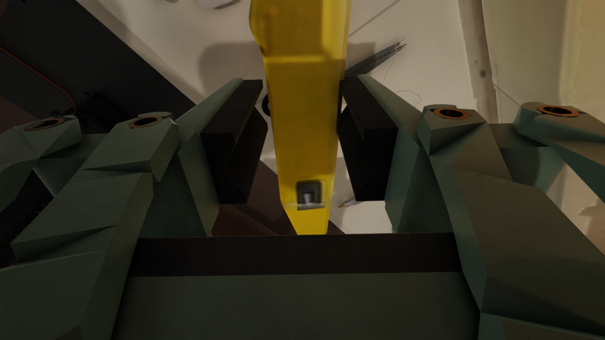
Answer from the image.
Q1. From the camera's point of view, is the point at (220, 98) or the yellow utility knife at (301, 139) farther away? Return JSON.
A1. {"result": "yellow utility knife at (301, 139)"}

Q2. Distance of the yellow utility knife at (301, 139) relative to the point at (243, 299), in centimeters? Return JSON.
A2. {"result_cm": 8.7}

Q3. Distance of the point at (48, 15) from the lens, in centimeters? Return JSON.
A3. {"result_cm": 47.8}

Q4. Can you measure the point at (263, 100) to the point at (526, 21), in centimeters? Return JSON.
A4. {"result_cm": 15.4}

Q5. Which one is farther, camera-wise: the point at (263, 100) or the point at (243, 299)? Return JSON.
A5. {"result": "point at (263, 100)"}

Q6. I'm wondering how far the point at (424, 241) is from the point at (220, 98). (in centimeters) Return JSON.
A6. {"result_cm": 6.7}

